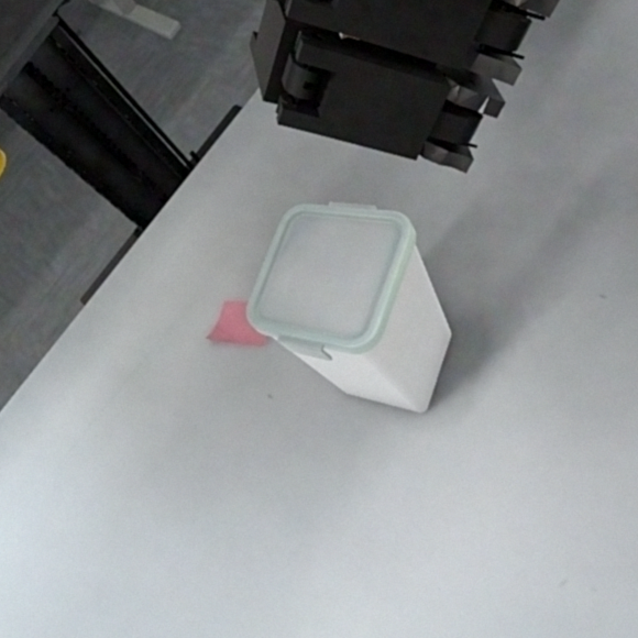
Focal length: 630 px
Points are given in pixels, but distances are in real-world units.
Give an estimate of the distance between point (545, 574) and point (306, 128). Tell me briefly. They're about 399 mm apart.
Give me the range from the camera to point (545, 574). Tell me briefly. About 466 mm from the camera.
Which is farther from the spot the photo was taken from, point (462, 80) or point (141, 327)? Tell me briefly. point (141, 327)
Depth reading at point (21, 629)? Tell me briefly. I'd say 607 mm.
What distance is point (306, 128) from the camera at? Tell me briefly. Around 205 mm.
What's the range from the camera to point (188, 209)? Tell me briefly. The depth is 759 mm.
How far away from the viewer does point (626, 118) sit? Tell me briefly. Maybe 595 mm.
